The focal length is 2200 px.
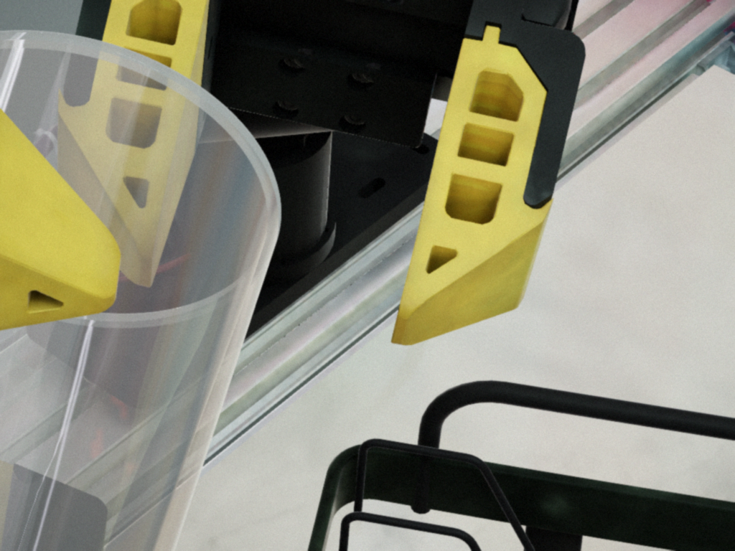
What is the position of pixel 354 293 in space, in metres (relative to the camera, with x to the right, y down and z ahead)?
(-0.005, 0.007, 0.928)

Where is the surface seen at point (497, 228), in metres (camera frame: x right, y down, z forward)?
(0.026, -0.010, 0.449)

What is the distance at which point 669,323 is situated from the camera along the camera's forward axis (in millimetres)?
921

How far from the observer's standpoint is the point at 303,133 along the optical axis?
86.2 centimetres

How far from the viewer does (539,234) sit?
1.489 ft

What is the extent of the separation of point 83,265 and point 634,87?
2.316ft

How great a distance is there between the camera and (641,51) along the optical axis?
1.082 metres

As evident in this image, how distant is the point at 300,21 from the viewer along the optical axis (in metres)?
0.500

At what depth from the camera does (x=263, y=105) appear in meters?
0.519

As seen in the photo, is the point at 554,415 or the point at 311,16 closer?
the point at 311,16

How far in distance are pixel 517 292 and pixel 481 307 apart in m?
0.010

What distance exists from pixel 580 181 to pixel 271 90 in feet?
1.600

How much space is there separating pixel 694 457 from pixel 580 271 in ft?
0.372

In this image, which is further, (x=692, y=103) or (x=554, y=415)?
(x=692, y=103)

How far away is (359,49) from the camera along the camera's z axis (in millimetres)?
505

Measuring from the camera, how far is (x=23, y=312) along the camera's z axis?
36.5cm

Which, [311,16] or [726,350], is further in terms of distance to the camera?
[726,350]

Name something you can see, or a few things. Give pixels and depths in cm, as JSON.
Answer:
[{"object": "black dish rack", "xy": [579, 513], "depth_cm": 51.4}]
